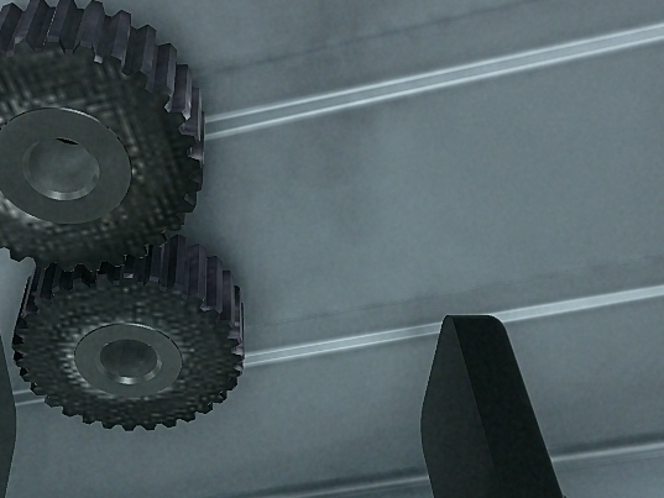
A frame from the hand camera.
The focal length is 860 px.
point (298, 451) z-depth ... 15.1 cm
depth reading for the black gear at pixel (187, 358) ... 11.7 cm
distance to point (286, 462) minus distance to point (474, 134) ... 4.2 cm
